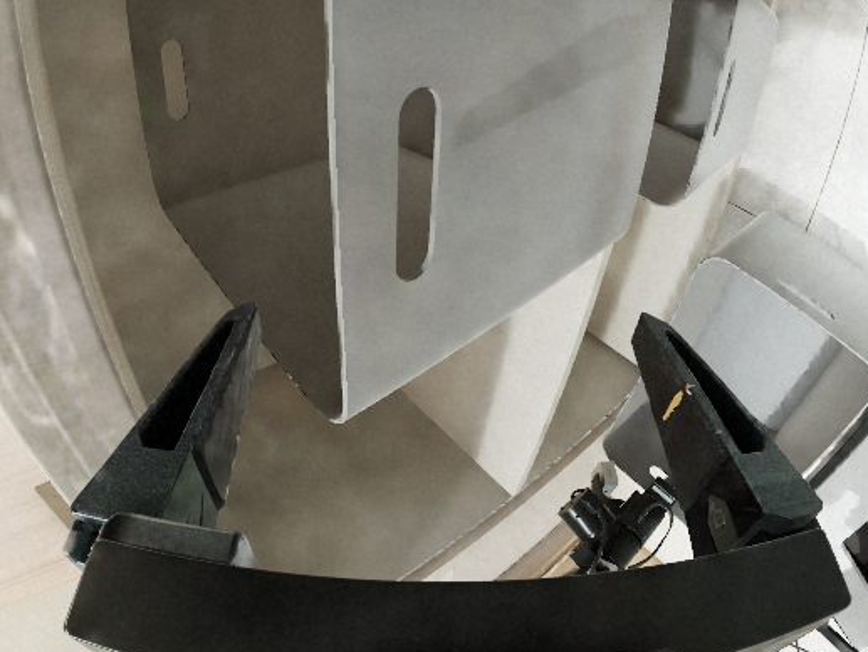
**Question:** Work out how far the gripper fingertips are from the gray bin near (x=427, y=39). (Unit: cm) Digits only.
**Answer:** 10.3

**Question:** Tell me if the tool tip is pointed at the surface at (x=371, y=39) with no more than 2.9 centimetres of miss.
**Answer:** No.

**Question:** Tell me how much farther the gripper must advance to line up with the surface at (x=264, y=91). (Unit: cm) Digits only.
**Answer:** 41.9

